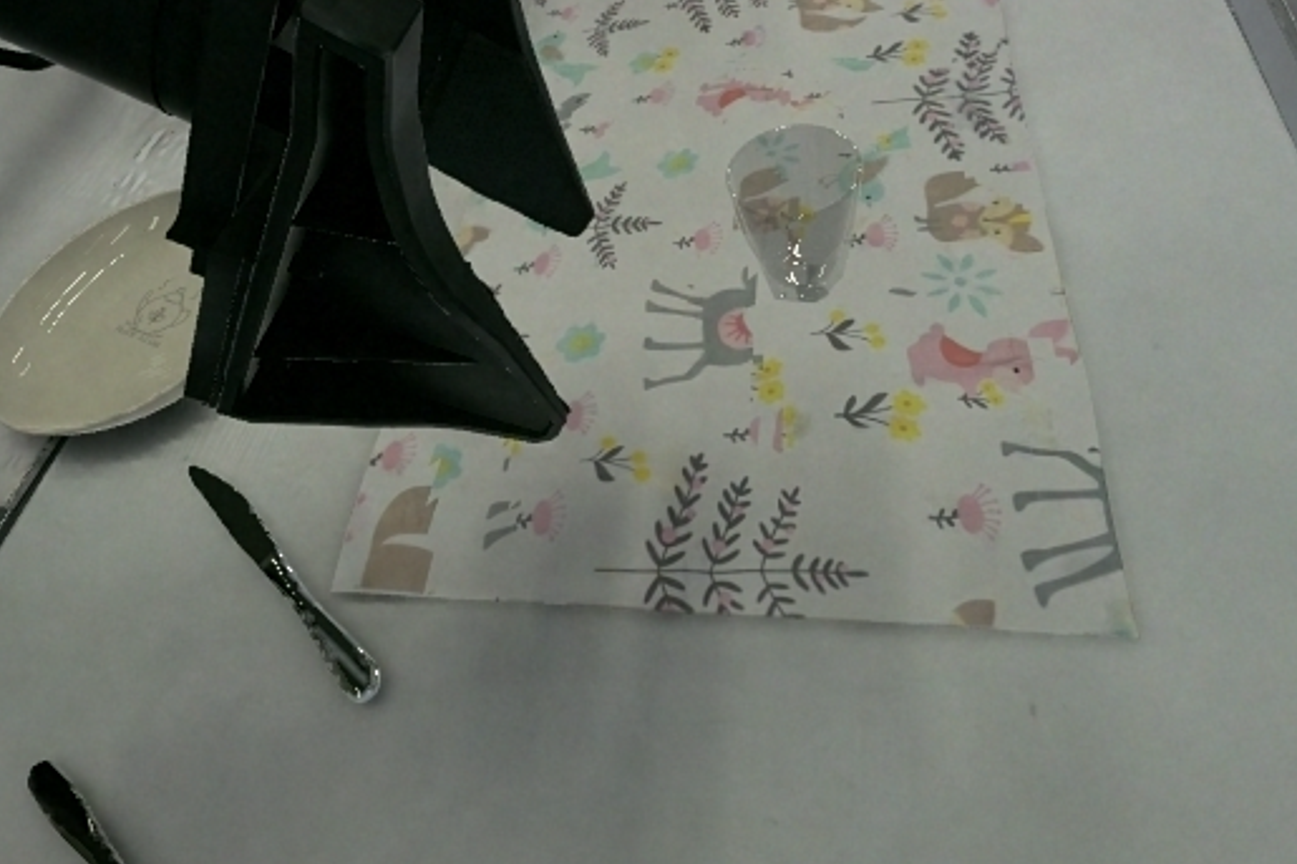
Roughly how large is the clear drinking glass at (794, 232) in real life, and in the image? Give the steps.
Physical span ≈ 8.8 cm
Edges: (794, 123), (794, 302)
Span in the image = 302 − 123 = 179 px
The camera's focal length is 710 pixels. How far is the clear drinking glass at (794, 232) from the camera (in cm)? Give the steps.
Distance = focal length × physical span ÷ span in the image = 710 × 8.8 ÷ 179 = 34.9 cm
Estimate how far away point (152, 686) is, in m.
0.34
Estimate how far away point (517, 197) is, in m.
0.26
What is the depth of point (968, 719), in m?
0.27
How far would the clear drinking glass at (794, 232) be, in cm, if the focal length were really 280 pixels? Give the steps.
Distance = focal length × physical span ÷ span in the image = 280 × 8.8 ÷ 179 = 13.8 cm
